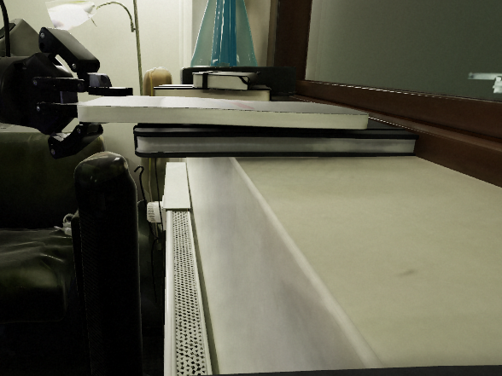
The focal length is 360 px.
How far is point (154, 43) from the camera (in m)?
1.71
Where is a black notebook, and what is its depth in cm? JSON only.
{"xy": [220, 81], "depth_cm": 39.9}
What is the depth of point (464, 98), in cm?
29.4
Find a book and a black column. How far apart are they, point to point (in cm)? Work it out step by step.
Book: at (167, 107), depth ~ 22.4 cm
Black column: at (122, 310), depth ~ 106.5 cm
Gap in the image plane ~ 51.4 cm
Depth gap = 106.5 - 22.4 = 84.1 cm
Total distance = sqrt(gap in the image plane**2 + depth gap**2) = sqrt(51.4**2 + 84.1**2) = 98.6 cm
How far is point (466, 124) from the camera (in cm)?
28.6
